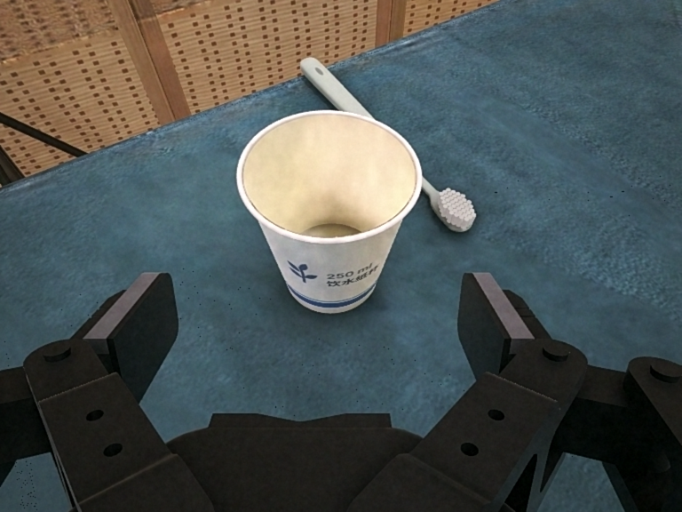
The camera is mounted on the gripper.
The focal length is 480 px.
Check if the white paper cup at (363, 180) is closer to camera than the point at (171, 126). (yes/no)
yes
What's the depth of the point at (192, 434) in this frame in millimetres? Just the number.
78
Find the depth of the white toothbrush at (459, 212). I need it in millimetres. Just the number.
273
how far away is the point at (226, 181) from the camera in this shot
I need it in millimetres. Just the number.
304
